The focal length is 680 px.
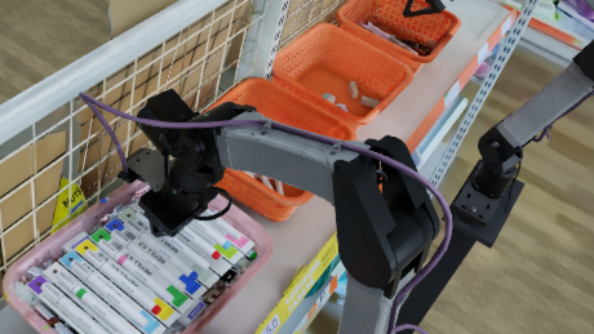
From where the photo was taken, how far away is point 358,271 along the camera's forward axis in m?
0.685

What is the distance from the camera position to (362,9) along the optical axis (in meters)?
1.680

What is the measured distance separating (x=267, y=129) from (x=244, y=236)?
1.135 feet

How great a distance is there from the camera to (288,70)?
4.764ft

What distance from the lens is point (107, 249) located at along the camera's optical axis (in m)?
0.963

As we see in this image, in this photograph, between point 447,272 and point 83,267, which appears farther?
point 447,272

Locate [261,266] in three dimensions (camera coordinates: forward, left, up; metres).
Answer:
(1.018, 0.053, -0.149)

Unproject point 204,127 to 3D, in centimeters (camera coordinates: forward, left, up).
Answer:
(75.9, 10.4, 4.5)

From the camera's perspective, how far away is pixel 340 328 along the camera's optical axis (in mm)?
784

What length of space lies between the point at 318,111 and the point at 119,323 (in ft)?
1.913

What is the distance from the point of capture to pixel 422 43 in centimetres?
172.2

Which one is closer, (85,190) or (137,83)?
(137,83)

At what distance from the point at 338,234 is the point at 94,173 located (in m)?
0.573

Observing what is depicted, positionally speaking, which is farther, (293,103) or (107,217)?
(293,103)

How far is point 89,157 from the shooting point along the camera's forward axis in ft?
3.441

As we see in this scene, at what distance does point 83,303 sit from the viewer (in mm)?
909

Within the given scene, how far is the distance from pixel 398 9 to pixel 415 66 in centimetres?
24.3

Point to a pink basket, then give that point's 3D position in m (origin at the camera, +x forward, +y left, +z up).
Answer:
[255,228], at (1.066, 0.066, -0.097)
